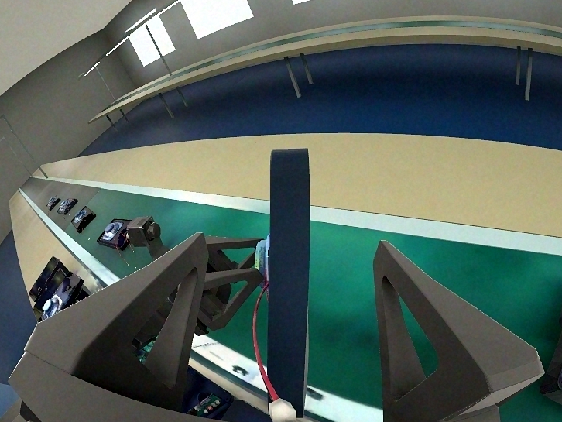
Can you tell how far the green circuit board at (203, 405) is from the camera?
(A) 0.438 m
(B) 0.285 m
(A) 0.438 m
Can you tell how far the spot at pixel (262, 158) is from the camera?
(A) 0.572 m
(B) 1.060 m
(B) 1.060 m
Can you tell how far the spot at pixel (163, 211) is from the camera?
(A) 3.028 m
(B) 5.165 m
(C) 1.041 m
(D) 1.775 m
(C) 1.041 m
Can you tell how far the spot at pixel (357, 161) is from the camera?
(A) 0.854 m
(B) 0.447 m
(A) 0.854 m
Can you tell how far the spot at pixel (497, 196) is from the camera?
(A) 0.567 m
(B) 1.173 m
(A) 0.567 m
Can you tell how far the spot at pixel (537, 265) is from the camera?
(A) 0.248 m
(B) 0.406 m
(B) 0.406 m
Measure how far the spot at pixel (357, 161) and the spot at pixel (163, 211) are from each other.
(A) 0.762 m
(B) 0.347 m
(C) 0.158 m
(D) 1.676 m
(A) 0.762 m
Compared with the spot at pixel (468, 265), is the spot at pixel (293, 361) farther from the camera?
(A) Yes
(B) No
(B) No
